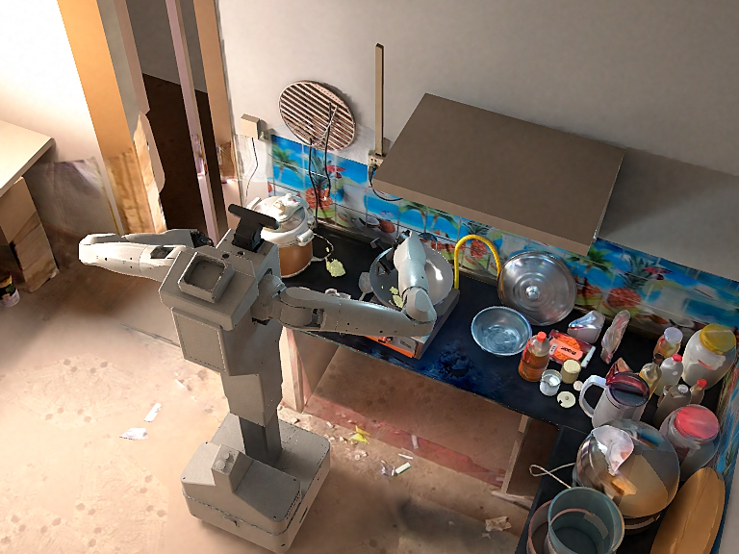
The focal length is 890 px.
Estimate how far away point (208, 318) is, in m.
2.754
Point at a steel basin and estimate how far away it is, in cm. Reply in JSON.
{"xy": [511, 337], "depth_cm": 371.1}
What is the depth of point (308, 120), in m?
3.587
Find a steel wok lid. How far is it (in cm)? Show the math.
Pixel: (525, 286)
Opposite edges: (504, 264), (571, 310)
Span in the image = sqrt((571 - 504)^2 + (310 - 264)^2) = 81 px
True span ≈ 33.3 cm
Distance from the camera = focal length * true span / span in the image = 890 * 33.3 / 81 = 365.9 cm
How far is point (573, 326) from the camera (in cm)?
367.5
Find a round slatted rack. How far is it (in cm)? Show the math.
Pixel: (336, 139)
Opposite edges: (287, 85), (347, 145)
Span in the image = sqrt((347 - 287)^2 + (145 - 85)^2) = 85 px
True span ≈ 33.7 cm
Distance from the camera = focal length * true span / span in the image = 890 * 33.7 / 85 = 352.9 cm
